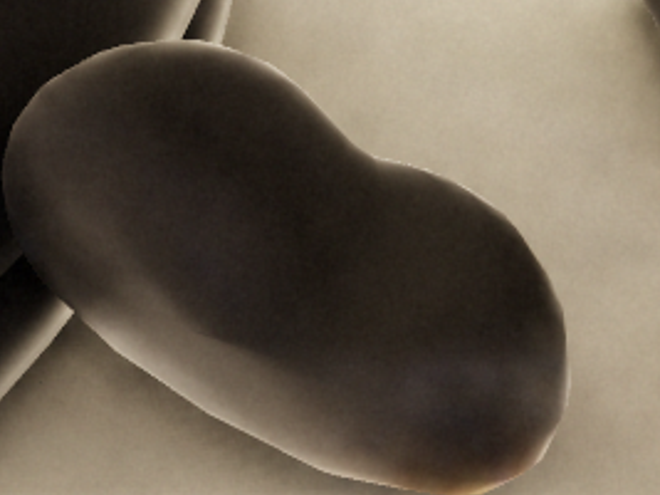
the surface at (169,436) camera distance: 0.108 metres
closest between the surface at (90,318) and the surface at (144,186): the surface at (144,186)
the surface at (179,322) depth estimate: 0.081 metres
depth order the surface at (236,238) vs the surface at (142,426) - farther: the surface at (142,426)
